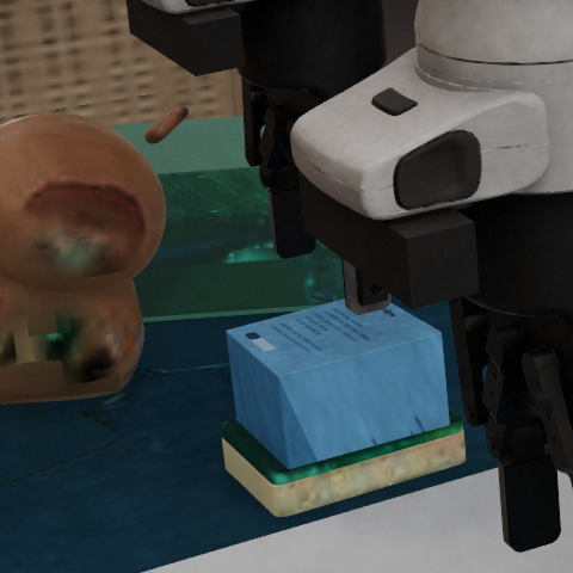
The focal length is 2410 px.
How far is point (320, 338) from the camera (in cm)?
124.6
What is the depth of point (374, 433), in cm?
124.2
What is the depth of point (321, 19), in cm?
115.2
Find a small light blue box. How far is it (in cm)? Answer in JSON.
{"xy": [380, 359], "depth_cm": 123.0}
